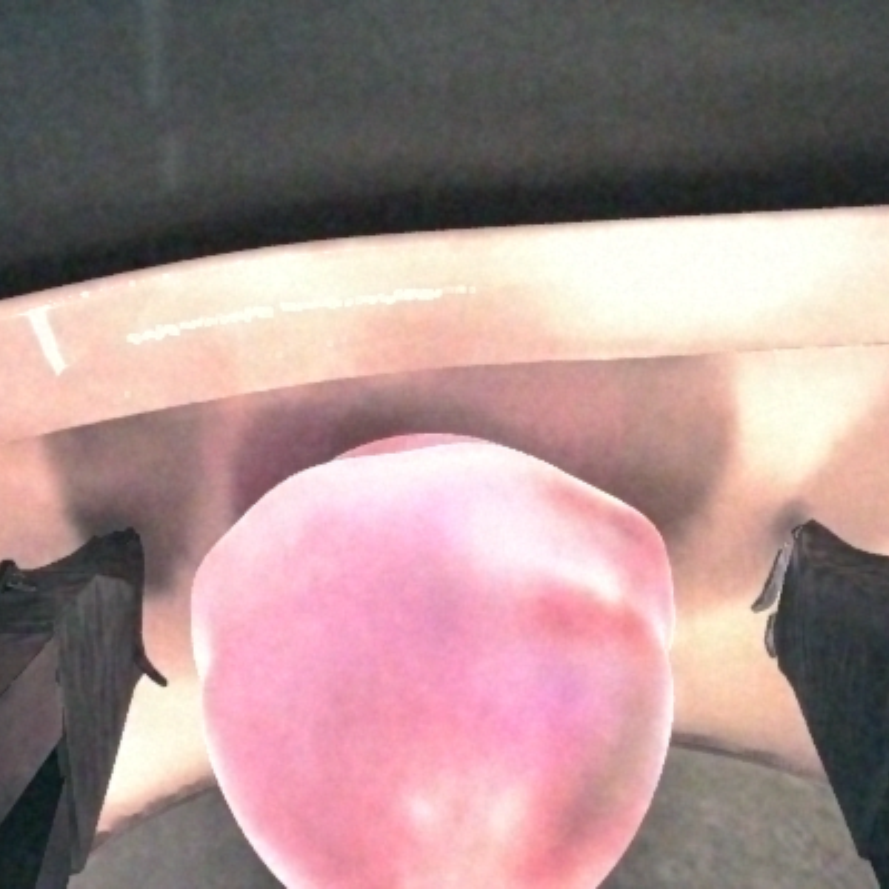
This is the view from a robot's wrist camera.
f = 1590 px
[INFO] left-right and up-down from the gripper's centerline to the spot at column 163, row 852: Left 3 cm; down 4 cm.
[INFO] the spot at column 110, row 881 sideways correction: Left 4 cm.
[INFO] TCP lateral offset to the spot at column 783, row 783: Right 4 cm.
[INFO] the spot at column 163, row 852 depth value: 18 cm.
